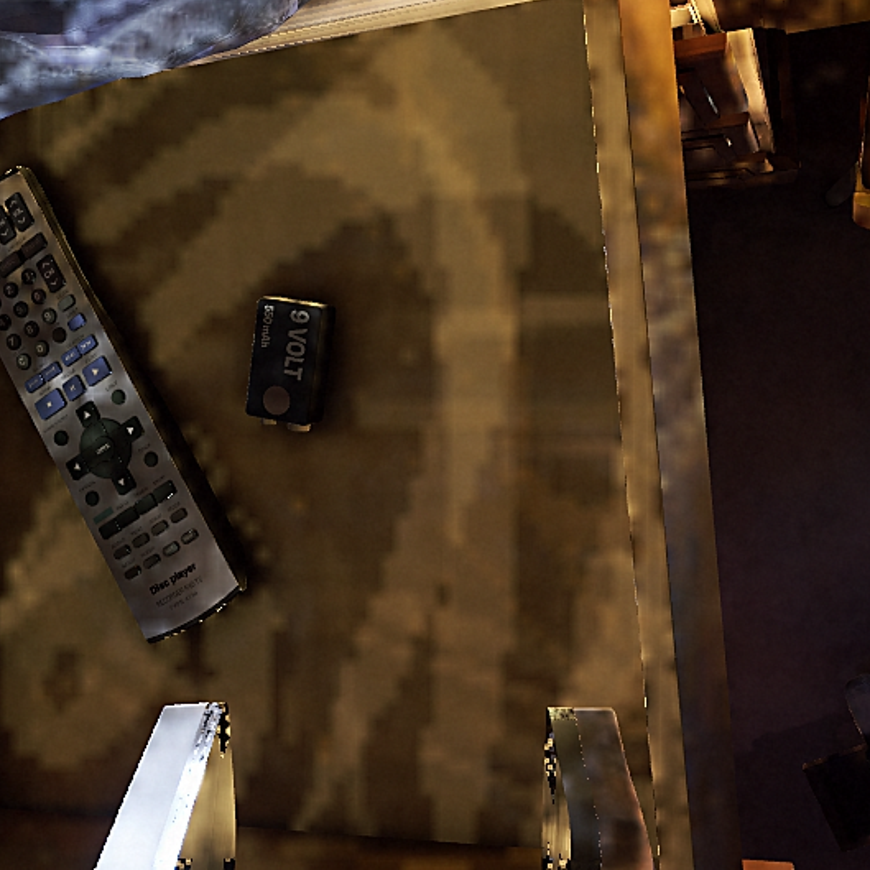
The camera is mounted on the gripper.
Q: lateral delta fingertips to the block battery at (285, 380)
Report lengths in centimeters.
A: left 4.8 cm
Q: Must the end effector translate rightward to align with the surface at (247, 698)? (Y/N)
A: N
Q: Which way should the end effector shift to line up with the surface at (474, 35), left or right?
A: right
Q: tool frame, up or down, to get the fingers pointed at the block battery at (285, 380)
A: down
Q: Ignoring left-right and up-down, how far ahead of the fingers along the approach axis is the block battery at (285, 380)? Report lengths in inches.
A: 12.1 in
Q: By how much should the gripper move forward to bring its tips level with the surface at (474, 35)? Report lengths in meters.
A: 0.324 m
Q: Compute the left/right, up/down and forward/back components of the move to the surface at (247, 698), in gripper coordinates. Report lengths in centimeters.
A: left 6.8 cm, down 16.8 cm, forward 30.9 cm
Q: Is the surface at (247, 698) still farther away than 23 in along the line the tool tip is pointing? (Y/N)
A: N
